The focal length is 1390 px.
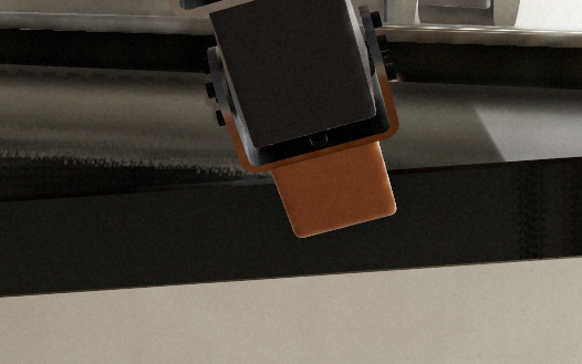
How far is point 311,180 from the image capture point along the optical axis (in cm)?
31.7

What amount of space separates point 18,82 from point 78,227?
4.74 inches

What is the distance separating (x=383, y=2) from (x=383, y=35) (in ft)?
0.563

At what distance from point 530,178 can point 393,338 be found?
1.684 feet

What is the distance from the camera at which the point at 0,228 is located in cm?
40.1

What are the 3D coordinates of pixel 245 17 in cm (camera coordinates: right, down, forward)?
(-0.9, -3.4, 28.5)

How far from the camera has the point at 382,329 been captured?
906 millimetres

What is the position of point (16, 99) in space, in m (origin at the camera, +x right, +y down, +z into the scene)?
(-0.097, -0.029, 0.486)

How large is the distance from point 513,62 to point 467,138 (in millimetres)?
42

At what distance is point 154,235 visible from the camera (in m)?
0.405

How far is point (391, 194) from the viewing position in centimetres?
32.6

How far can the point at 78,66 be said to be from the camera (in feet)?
1.681

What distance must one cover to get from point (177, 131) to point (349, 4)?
0.536 ft

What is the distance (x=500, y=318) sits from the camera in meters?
0.908

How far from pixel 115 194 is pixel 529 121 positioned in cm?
13.2

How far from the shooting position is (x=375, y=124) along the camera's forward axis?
311 mm

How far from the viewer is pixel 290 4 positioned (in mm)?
285

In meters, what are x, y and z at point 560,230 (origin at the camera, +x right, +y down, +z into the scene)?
(0.079, 0.014, 0.412)
